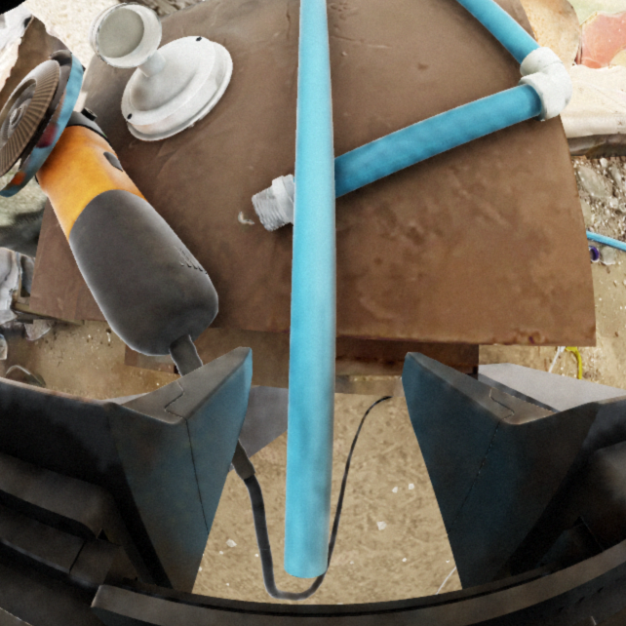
- the long blue pipe @ [305, 438] distance to camera (cm): 14.0
- further back: the white lamp holder @ [163, 78] or the black power cord @ [257, 493]: white lamp holder
- farther from camera (the point at [561, 18] vs the point at [229, 177]): point at [561, 18]
